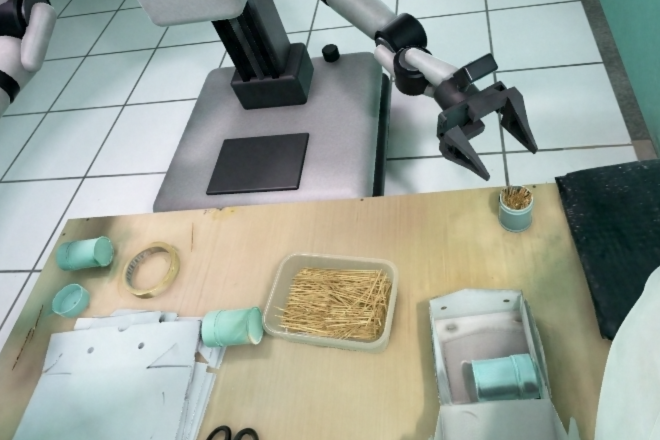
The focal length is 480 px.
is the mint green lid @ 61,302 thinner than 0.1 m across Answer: yep
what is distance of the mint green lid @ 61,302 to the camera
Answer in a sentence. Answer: The image puts the mint green lid @ 61,302 at a depth of 0.771 m.
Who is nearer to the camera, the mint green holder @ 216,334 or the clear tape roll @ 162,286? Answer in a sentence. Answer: From the camera's viewpoint, the closer of the mint green holder @ 216,334 and the clear tape roll @ 162,286 is the mint green holder.
